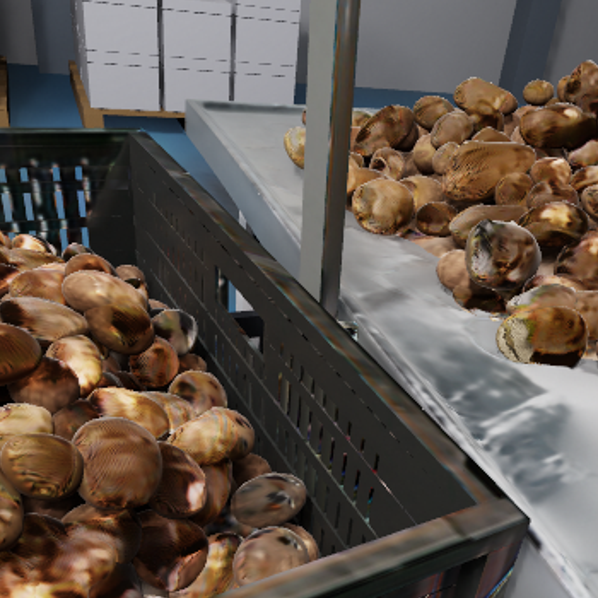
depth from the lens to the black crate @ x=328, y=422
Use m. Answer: 0.421
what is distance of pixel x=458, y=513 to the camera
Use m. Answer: 0.289
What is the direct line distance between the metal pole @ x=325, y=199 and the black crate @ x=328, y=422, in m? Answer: 0.135
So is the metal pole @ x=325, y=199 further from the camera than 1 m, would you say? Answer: No
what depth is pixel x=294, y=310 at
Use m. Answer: 0.443
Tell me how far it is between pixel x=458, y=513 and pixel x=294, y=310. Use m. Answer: 0.188
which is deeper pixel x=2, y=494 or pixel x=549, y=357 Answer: pixel x=549, y=357
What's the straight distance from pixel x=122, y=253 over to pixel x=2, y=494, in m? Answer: 0.458
